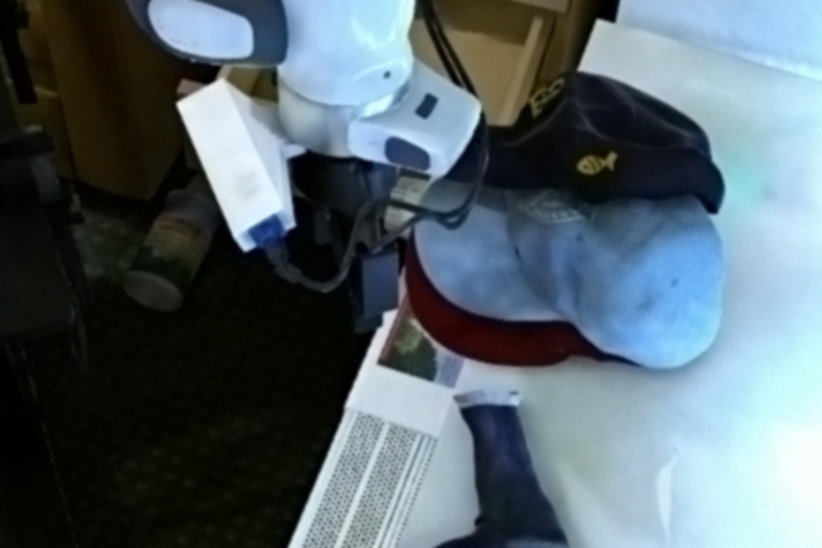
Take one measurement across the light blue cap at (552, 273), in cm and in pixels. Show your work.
Actual span ≈ 24.3 cm
Edge pixels: (421, 265), (721, 284)
Apparent span = √((721 − 421)² + (284 − 265)²) = 301 px
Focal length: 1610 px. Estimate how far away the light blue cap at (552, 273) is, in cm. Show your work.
Depth = focal length × actual span / apparent span = 1610 × 24.3 / 301 = 130.0 cm
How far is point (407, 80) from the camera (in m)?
1.04
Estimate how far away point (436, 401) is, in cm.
147.2
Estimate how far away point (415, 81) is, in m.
1.05
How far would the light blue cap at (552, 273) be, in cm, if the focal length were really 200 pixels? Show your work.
Depth = focal length × actual span / apparent span = 200 × 24.3 / 301 = 16.1 cm
